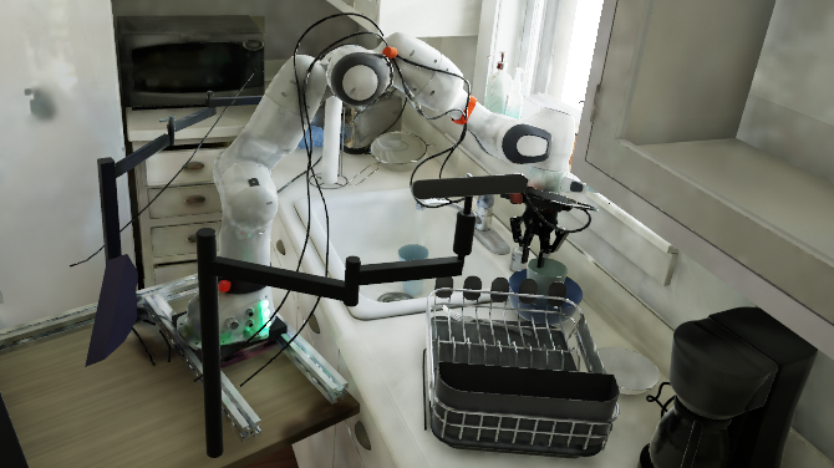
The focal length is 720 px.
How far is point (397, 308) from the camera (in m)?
1.639
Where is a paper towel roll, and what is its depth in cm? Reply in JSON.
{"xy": [329, 162], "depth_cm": 223.4}
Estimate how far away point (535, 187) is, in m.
1.571
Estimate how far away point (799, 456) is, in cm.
121.8
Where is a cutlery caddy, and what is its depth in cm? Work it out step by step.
Pixel: (472, 385)
Endpoints: (435, 384), (617, 398)
Apparent size = √((617 - 435)² + (398 - 384)²) = 183 px
Physical size ≈ 31.9 cm
Distance = focal length · physical size / apparent size = 720 · 31.9 / 183 = 125.5 cm
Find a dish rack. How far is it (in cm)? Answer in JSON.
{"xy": [554, 291], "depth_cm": 154.5}
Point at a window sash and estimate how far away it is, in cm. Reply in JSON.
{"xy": [533, 25], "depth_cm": 205.2}
